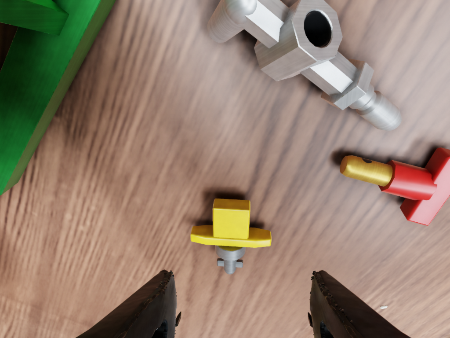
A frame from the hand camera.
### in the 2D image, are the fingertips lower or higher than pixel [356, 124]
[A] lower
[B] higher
[A]

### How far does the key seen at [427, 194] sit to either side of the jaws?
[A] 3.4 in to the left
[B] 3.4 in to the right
[B]

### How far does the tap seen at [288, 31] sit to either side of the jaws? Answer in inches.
0.5 in to the right.

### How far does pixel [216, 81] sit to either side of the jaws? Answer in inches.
0.5 in to the left.

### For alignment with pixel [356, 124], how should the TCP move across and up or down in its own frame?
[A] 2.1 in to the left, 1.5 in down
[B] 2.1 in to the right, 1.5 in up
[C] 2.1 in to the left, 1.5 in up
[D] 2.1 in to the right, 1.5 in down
[B]

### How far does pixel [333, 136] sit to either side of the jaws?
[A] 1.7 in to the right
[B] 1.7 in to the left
[A]

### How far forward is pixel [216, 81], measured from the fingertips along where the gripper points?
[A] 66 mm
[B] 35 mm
[A]

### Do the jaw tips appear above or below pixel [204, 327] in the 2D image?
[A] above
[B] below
[A]

